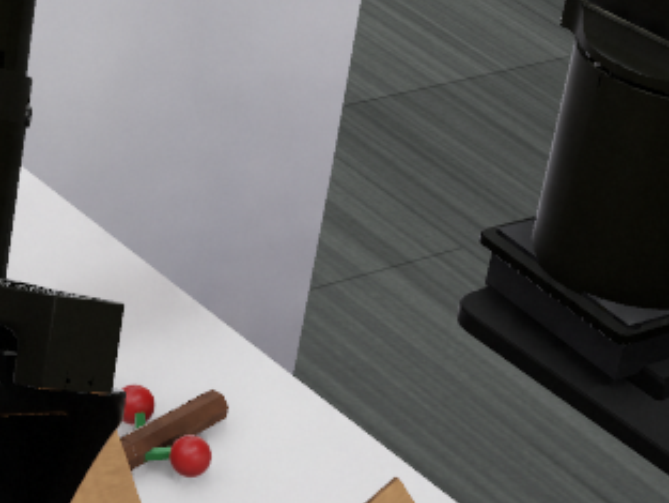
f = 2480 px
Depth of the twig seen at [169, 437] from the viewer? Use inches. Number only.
32.3
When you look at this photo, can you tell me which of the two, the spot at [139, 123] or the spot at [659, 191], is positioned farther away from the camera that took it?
spot at [139, 123]
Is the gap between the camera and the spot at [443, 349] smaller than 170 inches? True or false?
True.
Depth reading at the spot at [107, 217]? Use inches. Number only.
45.1
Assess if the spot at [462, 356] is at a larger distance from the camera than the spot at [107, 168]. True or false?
True.
